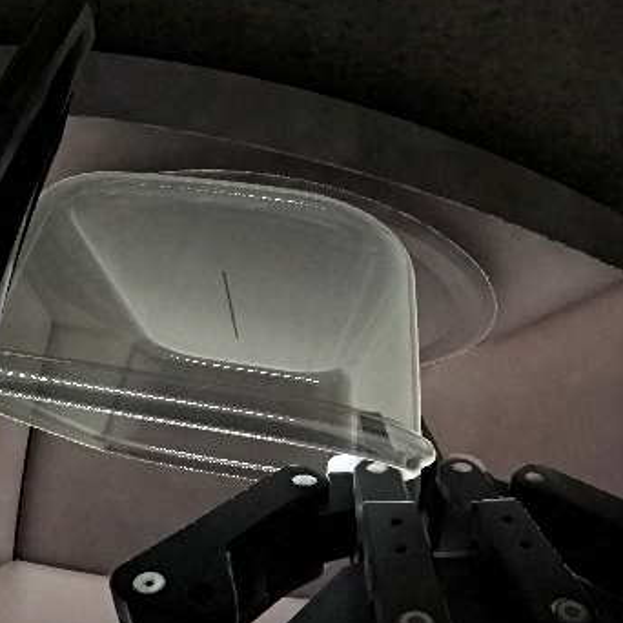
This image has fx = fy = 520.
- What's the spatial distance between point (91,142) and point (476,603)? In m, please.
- 0.195 meters
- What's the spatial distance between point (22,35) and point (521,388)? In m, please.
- 0.319 meters
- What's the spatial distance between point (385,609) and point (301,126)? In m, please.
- 0.153 meters
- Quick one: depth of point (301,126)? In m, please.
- 0.174 meters
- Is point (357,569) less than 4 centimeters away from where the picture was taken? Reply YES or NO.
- NO
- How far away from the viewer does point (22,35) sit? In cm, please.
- 17.9 centimeters
